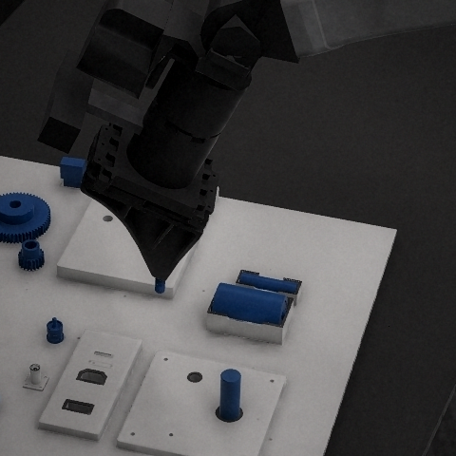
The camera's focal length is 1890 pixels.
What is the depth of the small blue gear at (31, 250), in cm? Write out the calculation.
Physical size ≈ 2.7 cm
Endpoints: (31, 239), (31, 270)
Size in pixels = 270 − 239 = 31 px
Depth = focal length × physical size ÷ size in pixels = 1890 × 2.7 ÷ 31 = 164.6 cm
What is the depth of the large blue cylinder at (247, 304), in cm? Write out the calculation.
Physical size ≈ 6.1 cm
Endpoints: (213, 298), (285, 312)
Size in pixels = √((285 − 213)² + (312 − 298)²) = 73 px
Depth = focal length × physical size ÷ size in pixels = 1890 × 6.1 ÷ 73 = 157.9 cm
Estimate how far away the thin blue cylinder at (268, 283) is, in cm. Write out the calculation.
Physical size ≈ 5.0 cm
Endpoints: (239, 278), (296, 289)
Size in pixels = √((296 − 239)² + (289 − 278)²) = 58 px
Depth = focal length × physical size ÷ size in pixels = 1890 × 5.0 ÷ 58 = 162.9 cm
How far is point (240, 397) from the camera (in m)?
1.522
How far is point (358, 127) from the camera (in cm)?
184.4
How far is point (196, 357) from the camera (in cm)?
155.7
